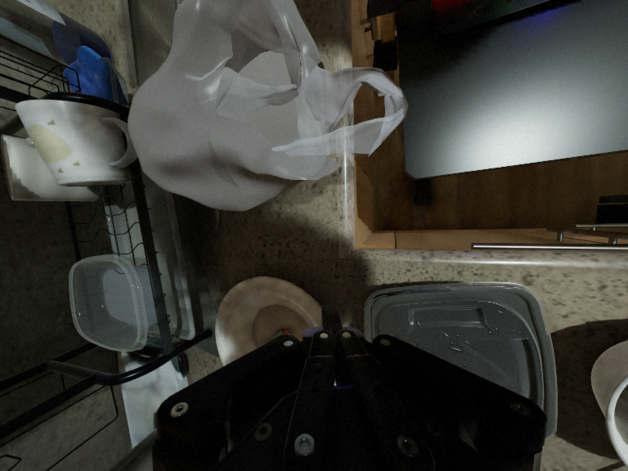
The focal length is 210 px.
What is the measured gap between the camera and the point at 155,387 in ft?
1.530

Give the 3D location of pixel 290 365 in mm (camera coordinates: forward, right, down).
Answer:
(98, -11, 62)

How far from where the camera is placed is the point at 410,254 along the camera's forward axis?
27.8 cm

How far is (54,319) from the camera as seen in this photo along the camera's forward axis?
0.430 metres

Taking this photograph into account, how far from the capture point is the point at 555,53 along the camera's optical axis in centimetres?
21.4

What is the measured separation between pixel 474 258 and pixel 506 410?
9.01 inches

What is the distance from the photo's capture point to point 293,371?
0.099m

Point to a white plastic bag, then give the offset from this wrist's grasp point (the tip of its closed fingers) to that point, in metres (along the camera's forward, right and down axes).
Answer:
(282, 125), offset (0.161, -0.059, -0.231)

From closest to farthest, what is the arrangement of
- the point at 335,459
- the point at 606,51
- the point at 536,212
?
the point at 335,459
the point at 606,51
the point at 536,212

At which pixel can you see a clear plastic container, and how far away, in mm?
(125, 338), 366 mm

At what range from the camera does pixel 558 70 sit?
0.703 ft

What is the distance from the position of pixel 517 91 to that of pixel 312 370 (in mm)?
340

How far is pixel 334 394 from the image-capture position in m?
0.075

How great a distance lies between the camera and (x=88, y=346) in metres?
0.420

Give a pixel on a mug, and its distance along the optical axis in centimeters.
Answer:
[60, 143], 27.1 centimeters

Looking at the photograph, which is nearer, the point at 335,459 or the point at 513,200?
the point at 335,459

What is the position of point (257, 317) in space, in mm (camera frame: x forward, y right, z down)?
(363, -100, 144)

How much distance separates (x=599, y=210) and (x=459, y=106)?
1058 mm

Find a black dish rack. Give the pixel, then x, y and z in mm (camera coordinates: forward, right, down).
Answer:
(165, 334), at (342, -245, 163)

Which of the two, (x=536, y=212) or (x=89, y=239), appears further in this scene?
(x=536, y=212)

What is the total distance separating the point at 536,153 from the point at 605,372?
0.723 feet
